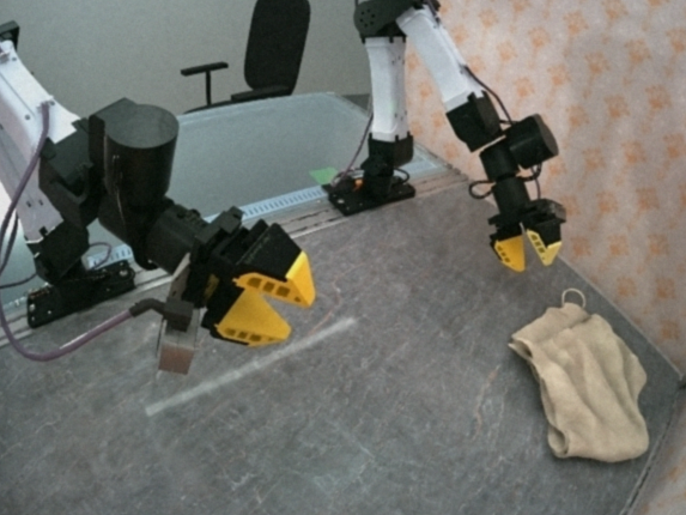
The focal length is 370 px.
**How far does the point at <263, 35> lie from the point of view of this shot? Give it in cm. Round it.**
164 centimeters

**In this picture, how far from the camera is the beige shorts @ <575, 385>? Give it in cm. Round it.**
46 centimeters

**How much greater is the camera distance to the point at <396, 339> than to the point at <224, 410>? Give it in cm. Round it.**
11 centimeters

**How much distance separates the camera from the point at <292, 10>? Give it in cm. Round it.**
146 centimeters

